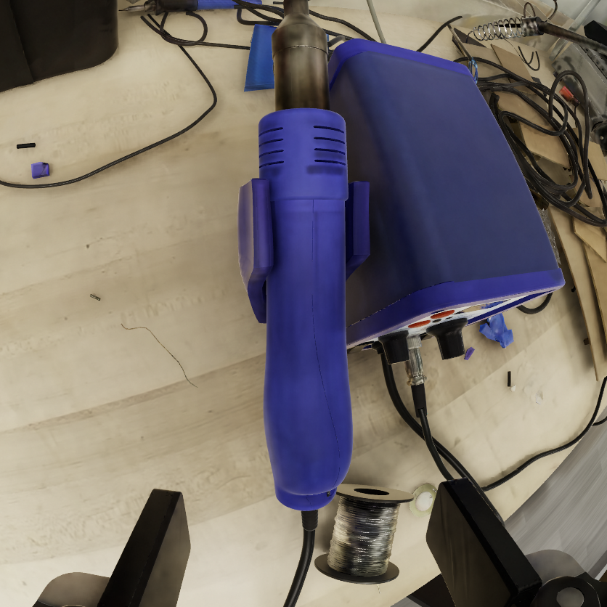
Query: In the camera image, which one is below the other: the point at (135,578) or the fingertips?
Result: The point at (135,578).
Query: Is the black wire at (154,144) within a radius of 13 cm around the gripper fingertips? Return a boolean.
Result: False
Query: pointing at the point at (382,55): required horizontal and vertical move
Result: 5 cm to the right, 17 cm up.
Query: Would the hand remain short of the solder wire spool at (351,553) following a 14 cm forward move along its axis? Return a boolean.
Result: False
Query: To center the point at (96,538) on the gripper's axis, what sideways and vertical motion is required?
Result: 12 cm to the left, 12 cm down.
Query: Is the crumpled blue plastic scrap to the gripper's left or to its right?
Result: Right.
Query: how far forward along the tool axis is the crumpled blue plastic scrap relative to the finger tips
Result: 21 cm.
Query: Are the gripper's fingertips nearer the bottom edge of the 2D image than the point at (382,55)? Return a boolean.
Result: True.
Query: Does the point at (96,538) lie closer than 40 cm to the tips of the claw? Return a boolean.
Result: True
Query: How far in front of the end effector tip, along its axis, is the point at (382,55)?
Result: 11 cm.
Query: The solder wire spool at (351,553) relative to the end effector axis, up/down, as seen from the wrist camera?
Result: 11 cm down.
